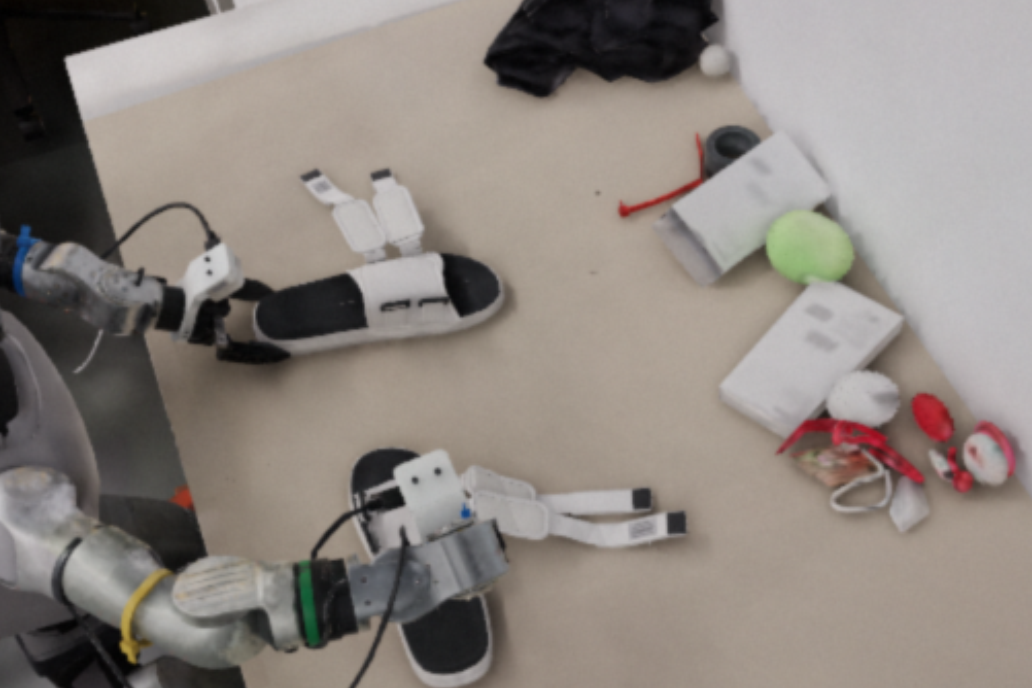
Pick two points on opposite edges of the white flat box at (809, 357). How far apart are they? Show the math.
Real size: about 9.3 cm
Opposite edges: (774, 325), (836, 381)
Size in the image = sqrt((836 - 774)^2 + (381 - 325)^2) = 84 px
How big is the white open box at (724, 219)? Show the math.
Real size: about 19.1 cm
Opposite edges: (676, 255), (807, 160)
Size in the image = sqrt((807 - 676)^2 + (255 - 160)^2) = 162 px
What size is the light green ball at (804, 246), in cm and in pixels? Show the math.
Real size: about 9.9 cm
Opposite edges: (766, 234), (850, 262)
Size in the image = sqrt((850 - 766)^2 + (262 - 234)^2) = 89 px
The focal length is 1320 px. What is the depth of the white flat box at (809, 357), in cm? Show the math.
Depth = focal length * real size / size in the image = 1320 * 9.3 / 84 = 146.1 cm
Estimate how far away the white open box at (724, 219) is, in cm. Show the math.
Depth = focal length * real size / size in the image = 1320 * 19.1 / 162 = 155.6 cm
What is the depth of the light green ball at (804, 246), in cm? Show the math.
Depth = focal length * real size / size in the image = 1320 * 9.9 / 89 = 146.8 cm
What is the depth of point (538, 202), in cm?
155.0
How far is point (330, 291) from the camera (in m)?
1.46
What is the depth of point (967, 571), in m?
1.26
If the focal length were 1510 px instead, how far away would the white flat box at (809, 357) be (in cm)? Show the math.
Depth = focal length * real size / size in the image = 1510 * 9.3 / 84 = 167.2 cm
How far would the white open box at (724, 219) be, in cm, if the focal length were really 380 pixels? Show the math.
Depth = focal length * real size / size in the image = 380 * 19.1 / 162 = 44.8 cm
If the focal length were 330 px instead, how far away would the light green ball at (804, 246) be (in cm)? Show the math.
Depth = focal length * real size / size in the image = 330 * 9.9 / 89 = 36.7 cm
